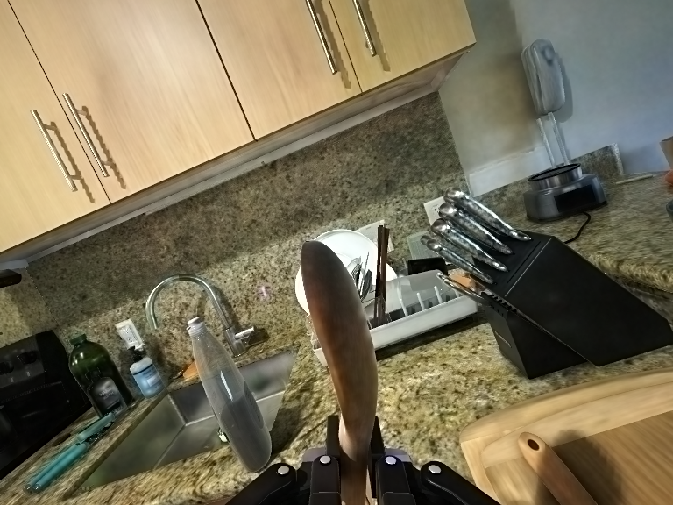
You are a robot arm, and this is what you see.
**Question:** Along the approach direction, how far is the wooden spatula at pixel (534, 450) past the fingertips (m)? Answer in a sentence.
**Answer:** The approach-axis offset between the TCP and the wooden spatula at pixel (534, 450) is 0.142 meters.

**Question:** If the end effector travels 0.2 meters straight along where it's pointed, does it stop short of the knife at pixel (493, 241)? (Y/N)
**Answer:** Y.

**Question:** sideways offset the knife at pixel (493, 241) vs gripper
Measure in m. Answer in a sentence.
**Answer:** The lateral offset of the knife at pixel (493, 241) from the gripper fingertips is 0.238 meters right.

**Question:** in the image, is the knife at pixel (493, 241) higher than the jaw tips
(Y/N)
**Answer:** Y.

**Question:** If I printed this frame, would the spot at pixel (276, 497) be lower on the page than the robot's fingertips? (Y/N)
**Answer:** Y.

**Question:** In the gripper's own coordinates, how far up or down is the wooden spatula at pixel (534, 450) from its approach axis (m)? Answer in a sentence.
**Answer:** The tool-frame vertical offset from the gripper line to the wooden spatula at pixel (534, 450) comes out to 0.105 meters down.

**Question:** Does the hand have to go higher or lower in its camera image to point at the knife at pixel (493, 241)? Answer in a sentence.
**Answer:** In the wrist camera image, pointing straight at the knife at pixel (493, 241) requires the gripper to move up.

